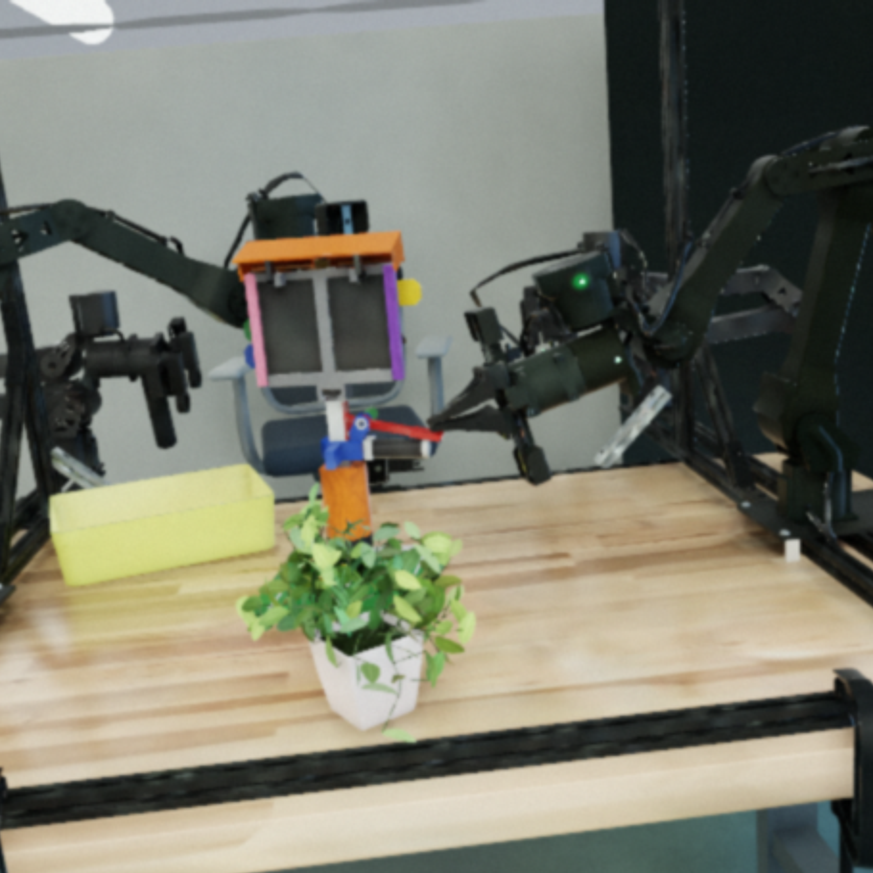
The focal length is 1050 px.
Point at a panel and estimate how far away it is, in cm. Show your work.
Position in the image: (294, 315)
Opposite edges: (251, 330), (316, 322)
Span in pixels = sqrt((316 - 251)^2 + (330 - 322)^2) = 65 px
Actual span ≈ 6.3 cm
Distance = focal length * actual span / span in pixels = 1050 * 6.3 / 65 = 101.8 cm
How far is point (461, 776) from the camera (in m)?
0.718
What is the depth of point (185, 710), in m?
0.849
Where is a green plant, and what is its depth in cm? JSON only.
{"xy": [375, 662], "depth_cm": 77.6}
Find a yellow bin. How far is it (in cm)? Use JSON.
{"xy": [202, 501], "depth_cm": 135.6}
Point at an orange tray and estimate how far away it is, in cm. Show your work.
Position in the image: (273, 254)
Opposite edges: (232, 262), (402, 250)
Span in pixels = sqrt((402 - 232)^2 + (262 - 250)^2) = 170 px
Actual span ≈ 15.9 cm
Distance = focal length * actual span / span in pixels = 1050 * 15.9 / 170 = 98.2 cm
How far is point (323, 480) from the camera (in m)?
1.043
